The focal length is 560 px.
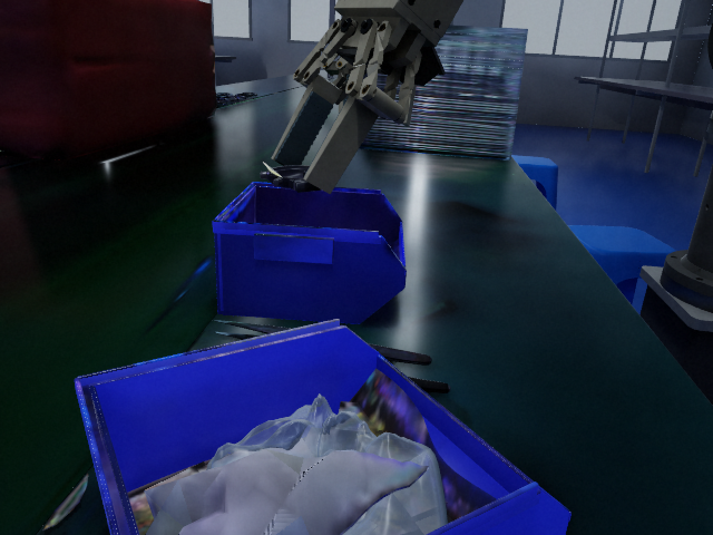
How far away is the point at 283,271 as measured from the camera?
34.7cm

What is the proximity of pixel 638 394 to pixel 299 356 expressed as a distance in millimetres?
195

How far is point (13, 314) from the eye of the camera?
0.35 meters

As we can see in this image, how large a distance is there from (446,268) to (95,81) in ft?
1.99

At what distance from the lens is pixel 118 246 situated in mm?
469

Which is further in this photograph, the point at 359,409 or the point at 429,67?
the point at 429,67

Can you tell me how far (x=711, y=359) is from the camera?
50.6 cm

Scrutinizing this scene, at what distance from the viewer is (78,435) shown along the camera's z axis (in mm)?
246

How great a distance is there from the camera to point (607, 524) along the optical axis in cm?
21.4

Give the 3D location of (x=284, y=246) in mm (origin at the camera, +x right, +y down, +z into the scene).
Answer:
(-43, -12, 337)

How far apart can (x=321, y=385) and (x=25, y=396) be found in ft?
0.50

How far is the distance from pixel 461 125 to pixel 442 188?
269mm

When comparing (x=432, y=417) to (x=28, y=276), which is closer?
(x=432, y=417)

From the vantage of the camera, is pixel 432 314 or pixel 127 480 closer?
pixel 127 480

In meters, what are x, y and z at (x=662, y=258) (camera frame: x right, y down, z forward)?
(0.817, -0.025, 1.495)

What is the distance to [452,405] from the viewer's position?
0.28m

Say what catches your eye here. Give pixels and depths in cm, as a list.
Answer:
- large blue tray (134, 421): 19.2 cm
- small blue tray (265, 265): 34.6 cm

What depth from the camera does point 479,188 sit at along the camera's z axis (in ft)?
2.45
